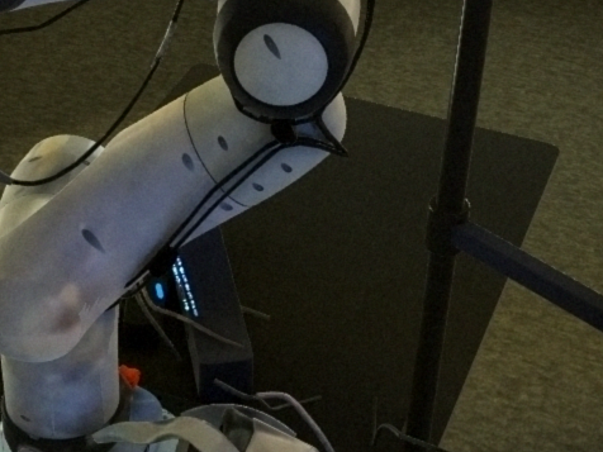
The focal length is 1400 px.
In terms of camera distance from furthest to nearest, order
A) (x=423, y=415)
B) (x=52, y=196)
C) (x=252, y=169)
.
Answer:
(x=423, y=415)
(x=52, y=196)
(x=252, y=169)

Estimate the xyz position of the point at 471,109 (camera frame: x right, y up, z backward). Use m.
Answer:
(0.152, 0.104, -1.251)

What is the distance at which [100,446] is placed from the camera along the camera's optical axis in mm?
1346

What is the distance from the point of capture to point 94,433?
4.281ft

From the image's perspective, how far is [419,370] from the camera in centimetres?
144.0

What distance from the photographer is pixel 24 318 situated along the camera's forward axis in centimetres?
114.1

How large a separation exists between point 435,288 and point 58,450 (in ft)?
1.298

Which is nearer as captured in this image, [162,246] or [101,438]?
[162,246]

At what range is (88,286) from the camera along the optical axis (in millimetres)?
1162

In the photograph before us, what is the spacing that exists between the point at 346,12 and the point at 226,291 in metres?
0.742

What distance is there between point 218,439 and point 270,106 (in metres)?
0.359

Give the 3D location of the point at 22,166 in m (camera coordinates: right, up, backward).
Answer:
(-0.254, 0.054, -1.273)

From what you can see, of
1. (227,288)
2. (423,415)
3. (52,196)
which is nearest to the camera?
(52,196)

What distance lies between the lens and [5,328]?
1.147 meters

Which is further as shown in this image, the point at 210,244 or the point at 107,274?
the point at 210,244

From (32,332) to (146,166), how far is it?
165mm

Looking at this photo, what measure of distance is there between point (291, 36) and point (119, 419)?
0.516m

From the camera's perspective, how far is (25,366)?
1.286 metres

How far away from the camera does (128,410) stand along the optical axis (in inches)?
54.72

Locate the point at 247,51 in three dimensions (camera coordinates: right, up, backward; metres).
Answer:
(-0.039, 0.125, -1.007)

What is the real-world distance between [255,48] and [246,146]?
13.2cm

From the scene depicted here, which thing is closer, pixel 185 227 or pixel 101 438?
pixel 185 227

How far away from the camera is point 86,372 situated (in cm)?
129.1
